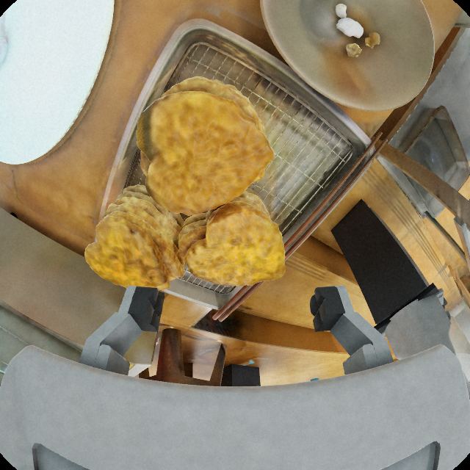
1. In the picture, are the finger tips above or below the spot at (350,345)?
above
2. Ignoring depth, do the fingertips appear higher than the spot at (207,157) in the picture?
no
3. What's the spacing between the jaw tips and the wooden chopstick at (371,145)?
~26.0 centimeters
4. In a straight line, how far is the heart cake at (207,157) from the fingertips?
~13.6 centimeters
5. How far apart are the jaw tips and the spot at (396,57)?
~32.4 centimeters
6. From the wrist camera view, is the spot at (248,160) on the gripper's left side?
no
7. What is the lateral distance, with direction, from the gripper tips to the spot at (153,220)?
left 10.3 centimeters
